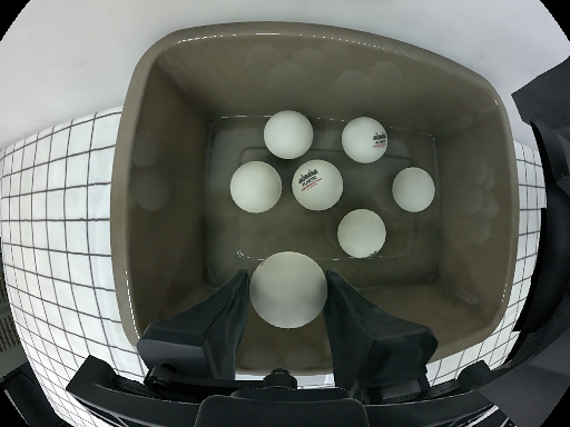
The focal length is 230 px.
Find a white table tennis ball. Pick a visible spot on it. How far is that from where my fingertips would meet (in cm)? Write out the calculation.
Where the fingertips would meet: pixel (288, 282), depth ≈ 12.1 cm
White table tennis ball: pixel (298, 291), depth ≈ 9.5 cm
Ahead = object depth − fingertip depth = 9.5 − 12.1 = -2.6 cm
Right of the fingertips ≈ 0.4 cm
Down from the fingertips ≈ -0.3 cm
Distance = √(ahead² + right² + down²) = √((-2.6)² + 0.4² + (-0.3)²) = 2.6 cm
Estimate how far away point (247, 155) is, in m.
0.20
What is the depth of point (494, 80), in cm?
12.1
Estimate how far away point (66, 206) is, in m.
0.19
